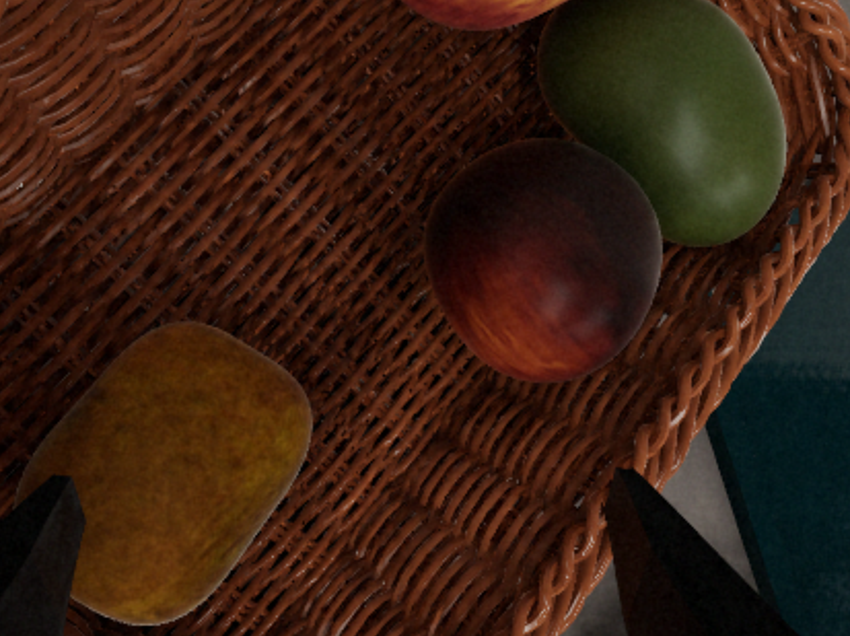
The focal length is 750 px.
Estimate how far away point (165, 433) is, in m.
0.16
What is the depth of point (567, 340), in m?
0.18
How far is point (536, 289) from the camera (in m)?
0.17
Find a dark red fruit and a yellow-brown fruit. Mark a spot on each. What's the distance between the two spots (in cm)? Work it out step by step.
Dark red fruit: pixel (515, 295), depth ≈ 17.5 cm
Yellow-brown fruit: pixel (157, 503), depth ≈ 15.8 cm
Gap across the image ≈ 9.0 cm
Depth gap = 17.5 − 15.8 = 1.7 cm
Straight-line distance = √(gap across the image² + depth gap²) = √(9.0² + 1.7²) = 9.2 cm
